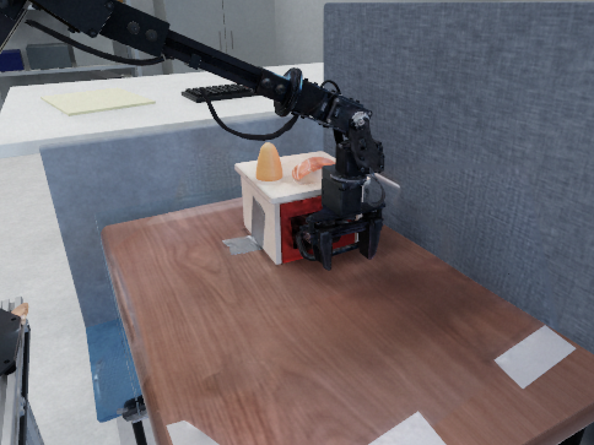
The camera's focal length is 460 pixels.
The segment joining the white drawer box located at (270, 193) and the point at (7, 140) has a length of 63.4 cm.
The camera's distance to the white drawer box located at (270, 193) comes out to 56.5 cm.
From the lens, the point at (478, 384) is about 40.8 cm away.
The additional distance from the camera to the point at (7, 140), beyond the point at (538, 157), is 44.9 cm.
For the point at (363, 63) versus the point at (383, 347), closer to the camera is the point at (383, 347).
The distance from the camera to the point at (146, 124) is 99.5 cm.
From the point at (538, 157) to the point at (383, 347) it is 24.4 cm.
